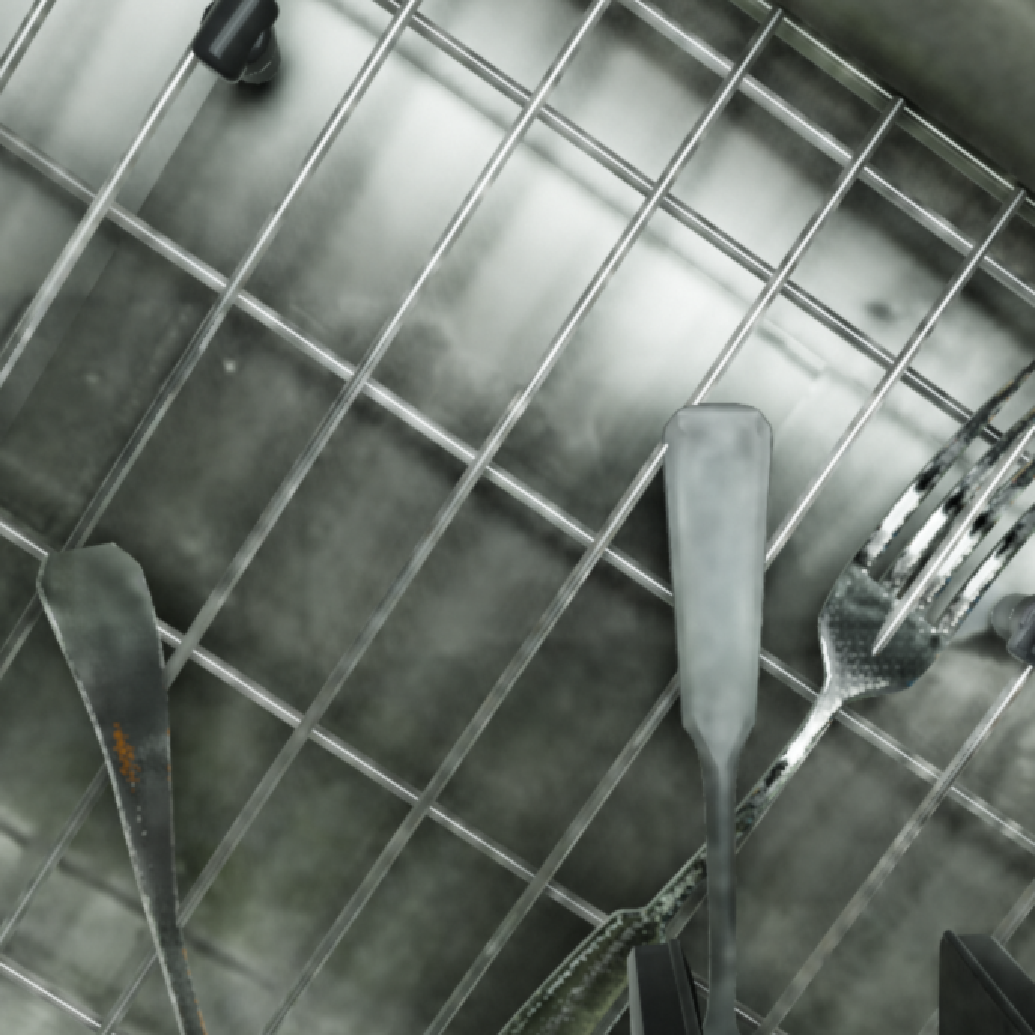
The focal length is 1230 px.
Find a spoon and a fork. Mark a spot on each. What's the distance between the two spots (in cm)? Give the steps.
Spoon: pixel (725, 560), depth ~ 22.5 cm
Fork: pixel (850, 593), depth ~ 23.0 cm
Difference in the image plane ~ 2.5 cm
Depth difference = 23.0 - 22.5 = 0.5 cm
Distance = sqrt(difference in the image plane**2 + depth difference**2) = sqrt(2.5**2 + 0.5**2) = 2.5 cm
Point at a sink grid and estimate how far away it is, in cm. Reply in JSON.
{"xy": [221, 35], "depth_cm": 21.3}
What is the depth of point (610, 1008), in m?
0.239
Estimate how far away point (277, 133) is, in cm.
23.7
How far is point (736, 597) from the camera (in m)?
0.224
